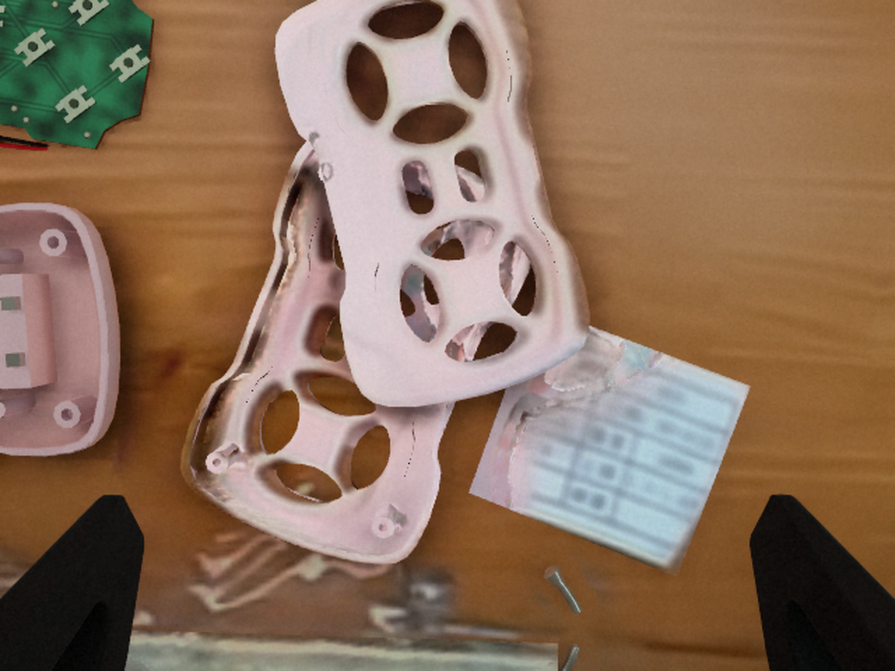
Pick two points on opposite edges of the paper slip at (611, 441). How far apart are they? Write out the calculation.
Actual size ≈ 5.1 cm
Opposite edges: (502, 400), (714, 481)
Size in the image = sqrt((714 - 502)^2 + (481 - 400)^2) = 227 px
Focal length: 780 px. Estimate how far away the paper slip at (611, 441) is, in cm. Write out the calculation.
Depth = focal length * actual size / size in the image = 780 * 5.1 / 227 = 17.5 cm
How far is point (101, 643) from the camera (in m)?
0.114
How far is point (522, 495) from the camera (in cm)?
17.9
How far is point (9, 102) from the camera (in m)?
0.176
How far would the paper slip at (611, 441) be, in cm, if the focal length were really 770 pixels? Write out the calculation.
Depth = focal length * actual size / size in the image = 770 * 5.1 / 227 = 17.3 cm
